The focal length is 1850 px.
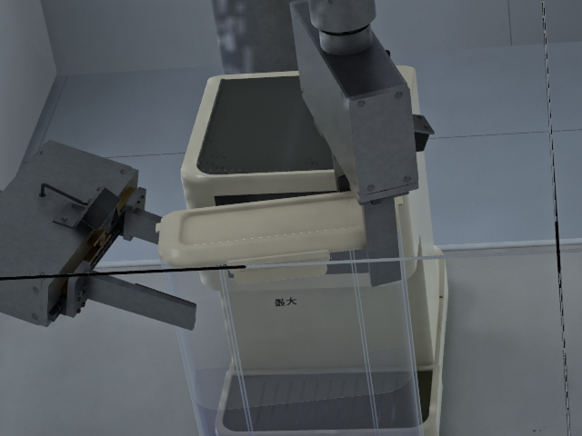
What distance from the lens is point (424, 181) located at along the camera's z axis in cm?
164.8

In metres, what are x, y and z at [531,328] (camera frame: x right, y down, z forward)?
(0.225, 0.103, 1.737)

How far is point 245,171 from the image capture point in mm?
1496

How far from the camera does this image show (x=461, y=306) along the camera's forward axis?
177.9 cm

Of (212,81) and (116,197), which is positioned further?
(212,81)

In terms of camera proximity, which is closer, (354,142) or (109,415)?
(354,142)

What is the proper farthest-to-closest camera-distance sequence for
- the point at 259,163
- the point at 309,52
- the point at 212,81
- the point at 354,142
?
1. the point at 212,81
2. the point at 259,163
3. the point at 309,52
4. the point at 354,142

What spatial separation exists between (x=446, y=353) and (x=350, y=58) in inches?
19.28

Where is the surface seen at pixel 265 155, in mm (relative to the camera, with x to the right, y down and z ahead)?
(-20, -51, 1511)

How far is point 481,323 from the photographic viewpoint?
5.750ft

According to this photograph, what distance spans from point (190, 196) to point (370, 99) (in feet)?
0.966

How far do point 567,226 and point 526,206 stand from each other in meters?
0.102

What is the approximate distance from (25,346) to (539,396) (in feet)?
1.674

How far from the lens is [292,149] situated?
4.969ft

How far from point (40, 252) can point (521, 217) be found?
201.0 centimetres

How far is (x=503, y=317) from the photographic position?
1.756 metres

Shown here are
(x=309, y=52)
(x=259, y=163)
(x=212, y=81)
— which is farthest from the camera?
(x=212, y=81)

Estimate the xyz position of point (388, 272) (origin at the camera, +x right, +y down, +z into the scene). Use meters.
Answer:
(0.073, 0.041, 1.389)

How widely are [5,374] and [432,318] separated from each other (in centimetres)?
42.1

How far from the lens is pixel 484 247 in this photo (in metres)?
1.852

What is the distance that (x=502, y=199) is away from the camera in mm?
3390

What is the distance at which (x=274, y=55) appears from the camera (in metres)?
1.966

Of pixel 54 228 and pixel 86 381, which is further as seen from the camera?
pixel 86 381
